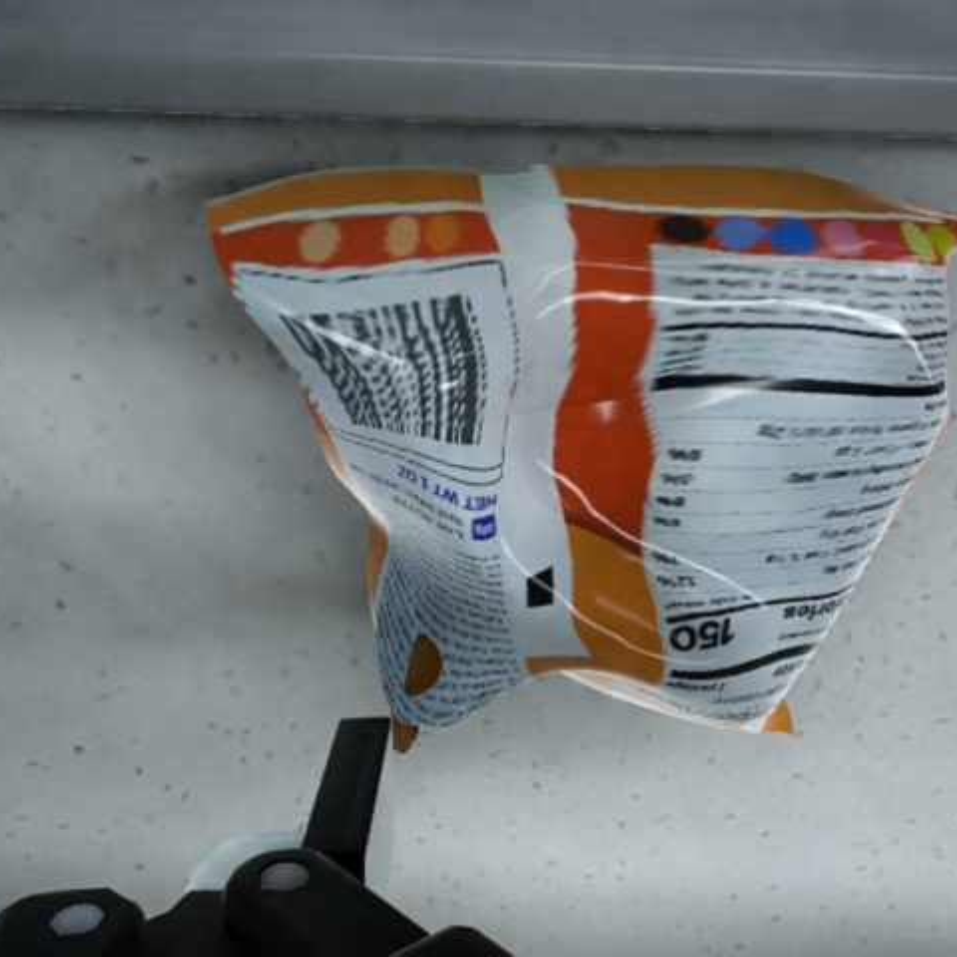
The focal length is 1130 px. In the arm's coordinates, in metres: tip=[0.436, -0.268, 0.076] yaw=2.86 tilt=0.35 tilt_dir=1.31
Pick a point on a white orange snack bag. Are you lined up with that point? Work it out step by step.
White orange snack bag: pixel (613, 509)
Spot straight below the gripper: (660, 650)
Gap right in the picture ≈ -0.007 m
Gap up in the picture ≈ 0.019 m
Picture right, in the arm's axes = (cos(yaw), sin(yaw)) = (cos(2.86), sin(2.86)) = (-0.961, 0.278)
Picture up, in the arm's axes = (-sin(yaw), cos(yaw)) = (-0.278, -0.961)
Move = gap right × picture right + gap up × picture up = -0.007 × (-0.961, 0.278) + 0.019 × (-0.278, -0.961) = (0.001, -0.020) m
Target = tip + move = (0.436, -0.268) + (0.001, -0.020) = (0.437, -0.288) m
Distance to move = √(0.001² + (-0.020)²) = 0.02002 m
Lined up (within 0.02 m)? 0.02002 ≥ 0.02, so no
